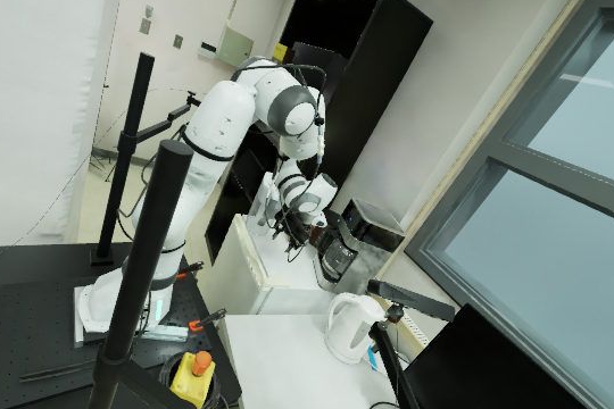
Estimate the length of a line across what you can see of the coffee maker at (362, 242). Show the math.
True size ~ 41.3 cm
Edges: (331, 293), (383, 209)
Size in the image = sqrt((383 - 331)**2 + (293 - 209)**2) = 99 px
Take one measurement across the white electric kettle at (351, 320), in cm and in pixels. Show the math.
True size ~ 23.2 cm
Edges: (334, 348), (367, 296)
Size in the image = sqrt((367 - 334)**2 + (348 - 296)**2) = 62 px
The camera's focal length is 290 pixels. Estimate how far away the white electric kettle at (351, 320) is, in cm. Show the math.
Distance = focal length * true size / size in the image = 290 * 23.2 / 62 = 108.5 cm
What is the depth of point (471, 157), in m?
1.17
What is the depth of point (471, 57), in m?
1.13
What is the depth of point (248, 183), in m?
2.08
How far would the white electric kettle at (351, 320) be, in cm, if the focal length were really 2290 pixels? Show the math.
Distance = focal length * true size / size in the image = 2290 * 23.2 / 62 = 856.9 cm
